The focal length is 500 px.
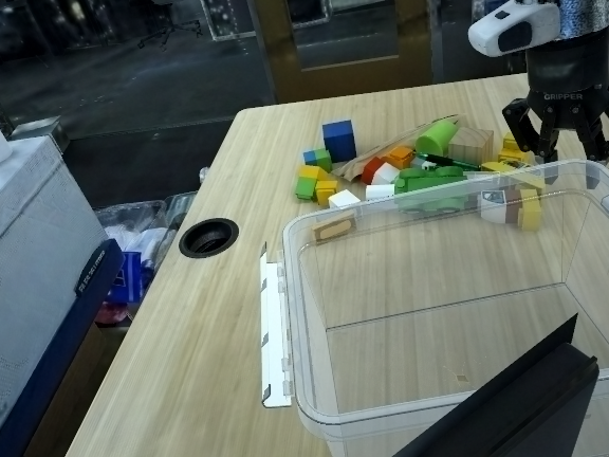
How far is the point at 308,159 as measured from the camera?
83.3 centimetres

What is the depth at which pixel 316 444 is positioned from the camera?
476 millimetres

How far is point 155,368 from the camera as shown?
1.917ft

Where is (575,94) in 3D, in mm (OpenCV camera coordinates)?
(280, -138, 527)

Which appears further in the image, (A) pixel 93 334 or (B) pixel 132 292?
(B) pixel 132 292

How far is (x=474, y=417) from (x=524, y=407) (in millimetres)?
10

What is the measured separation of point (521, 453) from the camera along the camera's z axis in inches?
4.16

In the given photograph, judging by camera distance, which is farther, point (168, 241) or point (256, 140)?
point (168, 241)

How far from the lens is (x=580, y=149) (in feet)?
2.52

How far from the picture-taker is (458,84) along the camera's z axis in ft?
3.35

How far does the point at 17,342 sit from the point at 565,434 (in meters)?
0.84

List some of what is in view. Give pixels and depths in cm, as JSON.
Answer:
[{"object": "blue block", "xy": [344, 141], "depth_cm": 84.3}, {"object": "orange block", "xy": [395, 159], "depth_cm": 77.0}, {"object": "green black pen", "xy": [432, 159], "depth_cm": 73.6}]

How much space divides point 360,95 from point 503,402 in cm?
101.4

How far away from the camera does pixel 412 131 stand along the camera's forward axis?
2.780 ft

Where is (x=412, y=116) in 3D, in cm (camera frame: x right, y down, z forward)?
(20.3, -20.9, 94.9)

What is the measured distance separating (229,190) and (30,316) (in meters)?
0.38

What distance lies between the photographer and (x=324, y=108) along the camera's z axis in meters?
1.05

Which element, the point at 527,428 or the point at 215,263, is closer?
the point at 527,428
